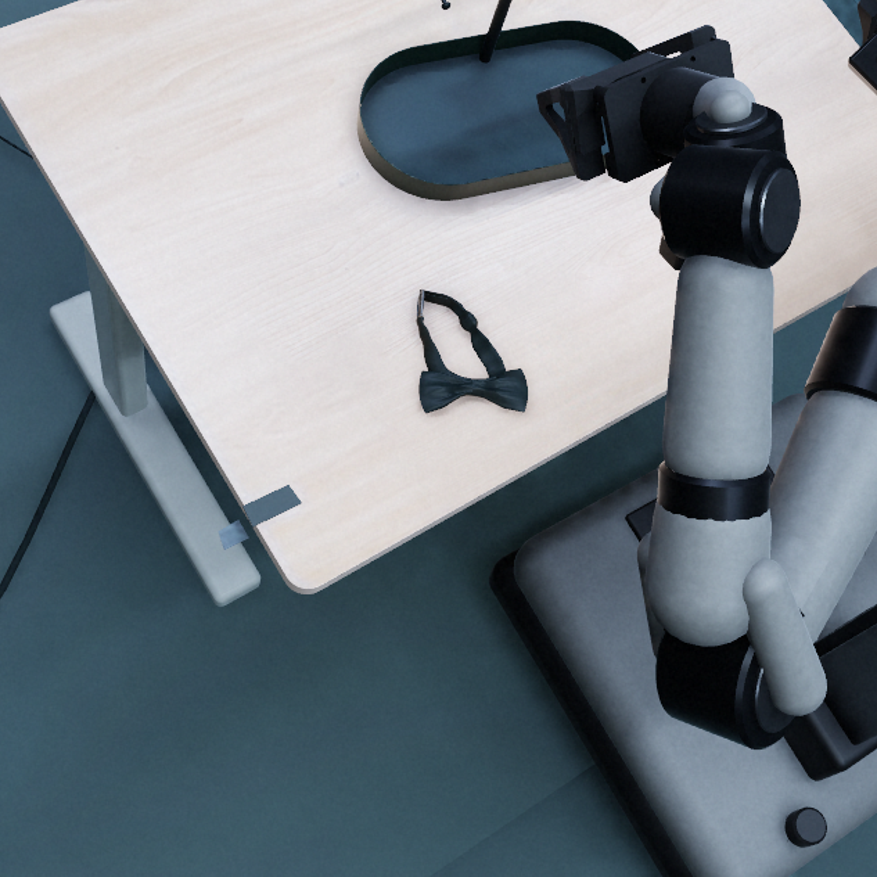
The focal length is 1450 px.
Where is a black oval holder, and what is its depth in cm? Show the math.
Location: (480, 142)
Edges: (363, 86), (632, 45)
Size in the image = sqrt((632 - 363)**2 + (86 - 45)**2) = 272 px
True size ~ 27.4 cm
Depth = focal length * true size / size in the image = 1450 * 27.4 / 272 = 146.1 cm
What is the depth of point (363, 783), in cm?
172.1
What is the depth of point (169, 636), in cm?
174.2
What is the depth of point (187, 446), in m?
1.84
